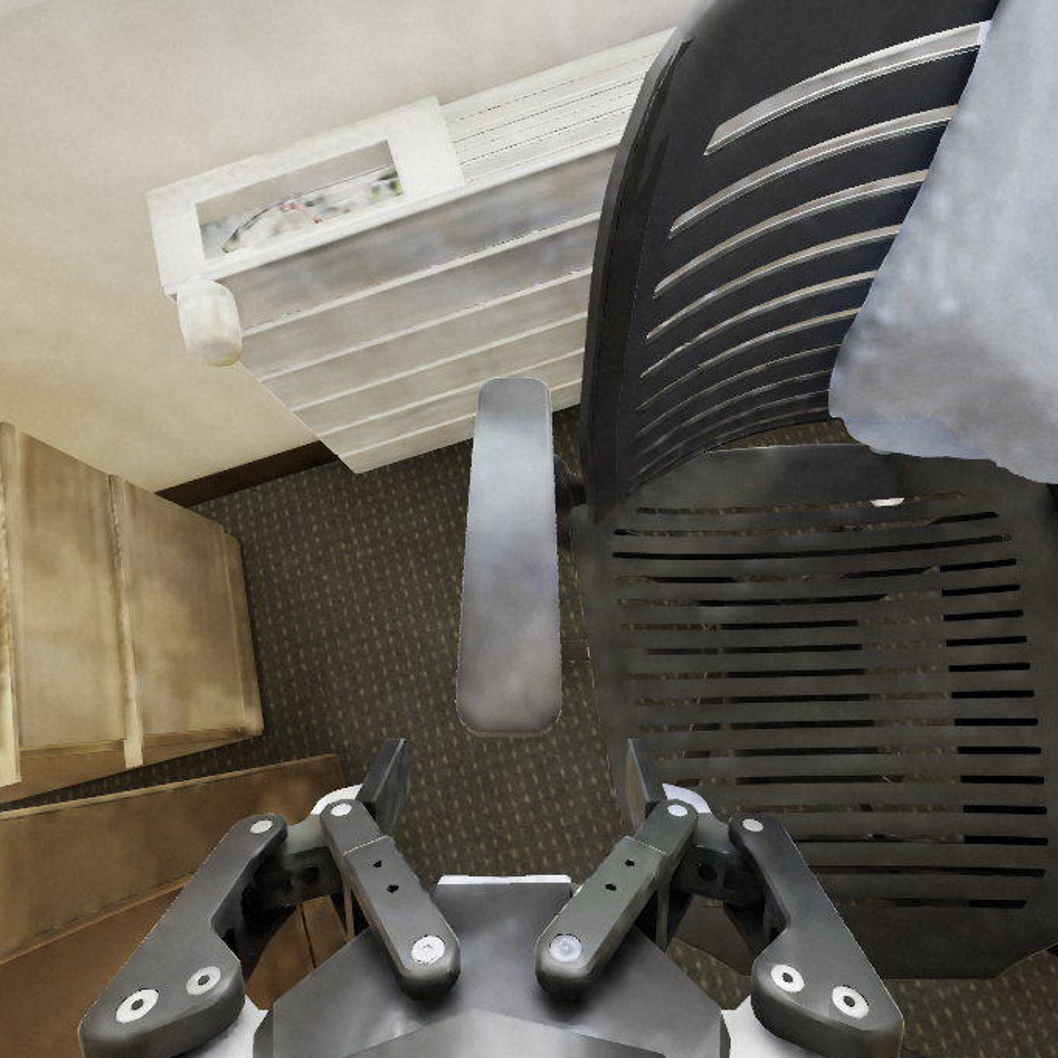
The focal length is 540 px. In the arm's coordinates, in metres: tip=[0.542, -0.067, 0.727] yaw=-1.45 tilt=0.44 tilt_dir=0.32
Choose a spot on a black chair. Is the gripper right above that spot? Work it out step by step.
Black chair: at (781, 31)
Where the gripper would land: (576, 707)
Error right in the image ≈ 0.103 m
Error up in the image ≈ 0.267 m
Image right, in the arm's axes = (cos(yaw), sin(yaw)) = (cos(-1.45), sin(-1.45)) = (0.121, -0.993)
Image up, in the arm's axes = (-sin(yaw), cos(yaw)) = (0.993, 0.121)
Move = error right × image right + error up × image up = 0.103 × (0.121, -0.993) + 0.267 × (0.993, 0.121) = (0.278, -0.070) m
New position = tip + move = (0.542, -0.067) + (0.278, -0.070) = (0.820, -0.137) m
Distance to move = √(0.278² + (-0.070)²) = 0.287 m
Lined up (within 0.02 m)? 0.287 ≥ 0.02, so no
